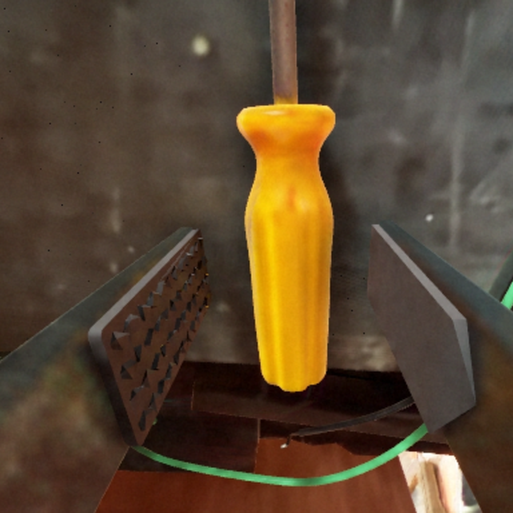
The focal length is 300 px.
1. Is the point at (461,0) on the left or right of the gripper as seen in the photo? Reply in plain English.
The answer is right.
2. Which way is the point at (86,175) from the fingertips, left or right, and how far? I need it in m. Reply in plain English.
My estimate is 0.063 m to the left.
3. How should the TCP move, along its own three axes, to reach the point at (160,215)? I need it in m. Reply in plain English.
You'd move 0.042 m to the left, 0.013 m up and 0.011 m forward.
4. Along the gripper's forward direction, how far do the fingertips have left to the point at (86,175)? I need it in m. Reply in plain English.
The point at (86,175): 0.011 m.
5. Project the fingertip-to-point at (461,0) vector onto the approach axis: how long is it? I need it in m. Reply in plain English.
Roughly 0.010 m ahead of the tips.
